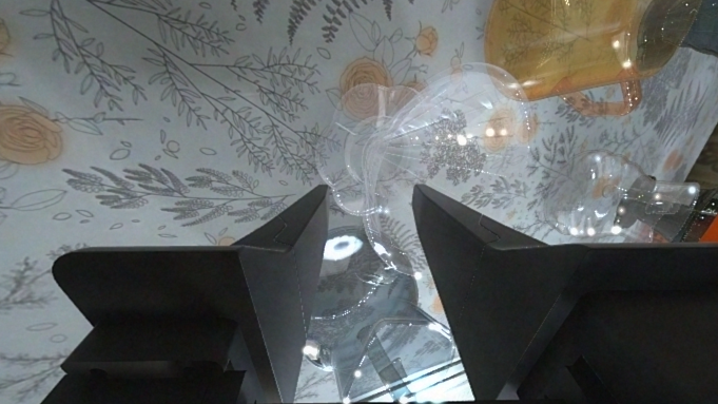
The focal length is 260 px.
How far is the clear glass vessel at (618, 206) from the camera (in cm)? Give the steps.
True size ≈ 8.1 cm
Opposite edges: (608, 236), (633, 162)
Size in pixels = √((633 − 608)² + (236 − 162)²) = 78 px
Depth = focal length × true size / size in pixels = 260 × 8.1 / 78 = 27.0 cm
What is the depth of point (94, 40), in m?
0.116
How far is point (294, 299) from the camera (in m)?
0.066
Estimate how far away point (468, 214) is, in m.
0.078
